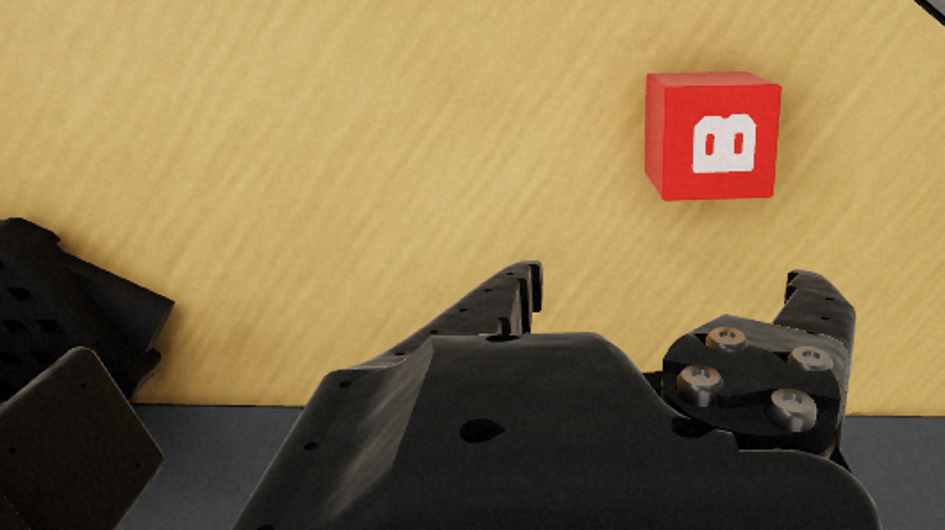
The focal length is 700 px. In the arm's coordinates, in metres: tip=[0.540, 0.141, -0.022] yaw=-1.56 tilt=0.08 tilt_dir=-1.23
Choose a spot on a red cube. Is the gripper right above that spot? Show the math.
Red cube: pixel (683, 141)
Going straight down, the gripper lands at: (583, 206)
Error right in the picture: about 0.022 m
Error up in the picture: about 0.027 m
Picture right, in the arm's axes = (cos(yaw), sin(yaw)) = (cos(-1.56), sin(-1.56)) = (0.011, -1.000)
Picture up, in the arm's axes = (-sin(yaw), cos(yaw)) = (1.000, 0.011)
Move = error right * picture right + error up * picture up = 0.022 * (0.011, -1.000) + 0.027 * (1.000, 0.011) = (0.027, -0.022) m
Goal = tip + move = (0.540, 0.141) + (0.027, -0.022) = (0.567, 0.119) m
Length of the move = sqrt(0.027^2 + (-0.022)^2) = 0.035 m
Lined up (within 0.02 m)? 0.035 >= 0.02, so no
